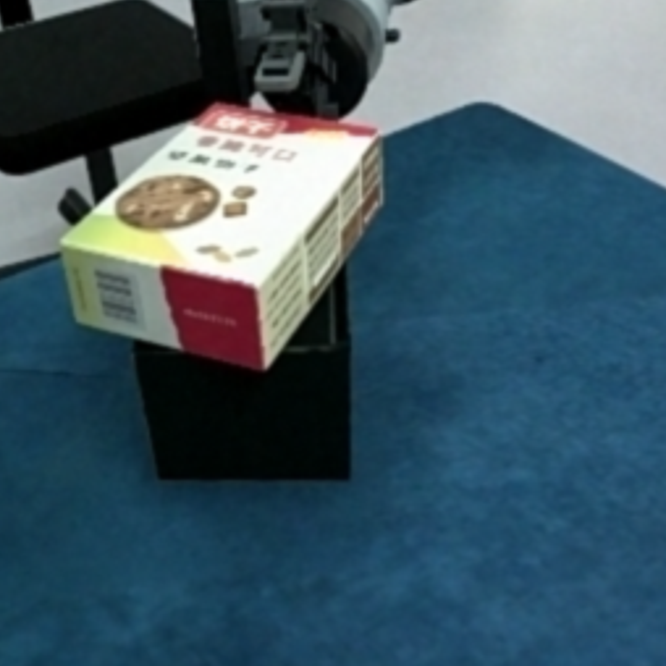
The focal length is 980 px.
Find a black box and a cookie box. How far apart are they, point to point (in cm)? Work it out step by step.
Black box: at (302, 407), depth ≈ 46.8 cm
Cookie box: at (284, 213), depth ≈ 44.8 cm
Gap in the image plane ≈ 9.1 cm
Depth gap = 46.8 − 44.8 = 2.0 cm
Distance = √(gap in the image plane² + depth gap²) = √(9.1² + 2.0²) = 9.3 cm
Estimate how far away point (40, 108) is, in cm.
143.8
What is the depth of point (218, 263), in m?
0.418
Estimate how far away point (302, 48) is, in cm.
53.8
